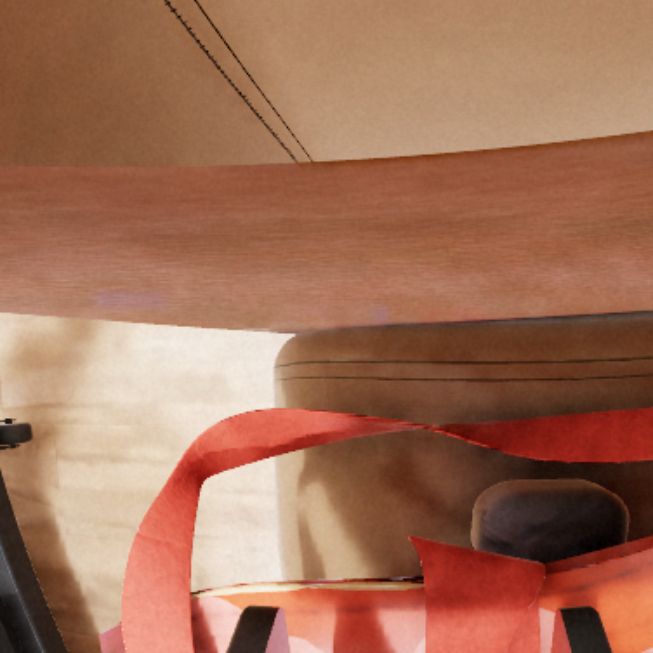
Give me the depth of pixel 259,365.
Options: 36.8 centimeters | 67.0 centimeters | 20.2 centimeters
67.0 centimeters

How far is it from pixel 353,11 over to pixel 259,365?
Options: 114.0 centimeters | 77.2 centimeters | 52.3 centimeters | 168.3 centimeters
52.3 centimeters

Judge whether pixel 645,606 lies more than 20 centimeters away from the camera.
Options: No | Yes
No

